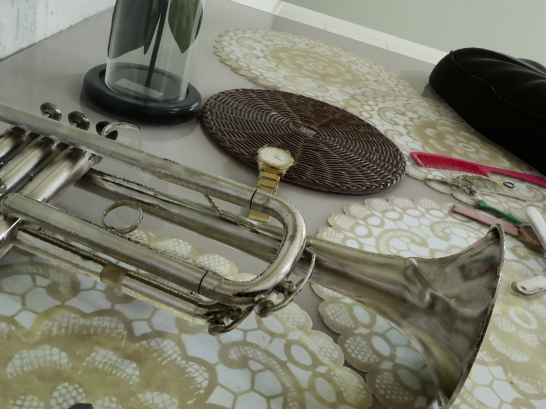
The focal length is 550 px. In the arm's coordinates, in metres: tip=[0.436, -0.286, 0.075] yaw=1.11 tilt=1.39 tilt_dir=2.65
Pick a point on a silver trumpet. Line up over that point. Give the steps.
Silver trumpet: pixel (441, 324)
Where the gripper would land: below the picture
Offset right in the picture ≈ 0.130 m
Offset up in the picture ≈ 0.170 m
Picture right, in the arm's axes = (cos(yaw), sin(yaw)) = (cos(1.11), sin(1.11)) = (0.445, 0.896)
Picture up, in the arm's axes = (-sin(yaw), cos(yaw)) = (-0.896, 0.445)
Move = offset right × picture right + offset up × picture up = 0.130 × (0.445, 0.896) + 0.170 × (-0.896, 0.445) = (-0.094, 0.192) m
New position = tip + move = (0.436, -0.286) + (-0.094, 0.192) = (0.342, -0.094) m
Distance to move = √((-0.094)² + 0.192²) = 0.214 m
Lined up before moving (within 0.02 m)? 0.214 ≥ 0.02, so no
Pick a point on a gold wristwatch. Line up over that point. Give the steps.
Gold wristwatch: pixel (277, 163)
Where the gripper would land: below the picture
Offset right in the picture ≈ 0.041 m
Offset up in the picture ≈ 0.406 m
Picture right, in the arm's axes = (cos(yaw), sin(yaw)) = (cos(1.11), sin(1.11)) = (0.445, 0.896)
Picture up, in the arm's axes = (-sin(yaw), cos(yaw)) = (-0.896, 0.445)
Move = offset right × picture right + offset up × picture up = 0.041 × (0.445, 0.896) + 0.406 × (-0.896, 0.445) = (-0.346, 0.217) m
New position = tip + move = (0.436, -0.286) + (-0.346, 0.217) = (0.090, -0.069) m
Distance to move = √((-0.346)² + 0.217²) = 0.408 m
Lined up before moving (within 0.02 m)? 0.408 ≥ 0.02, so no
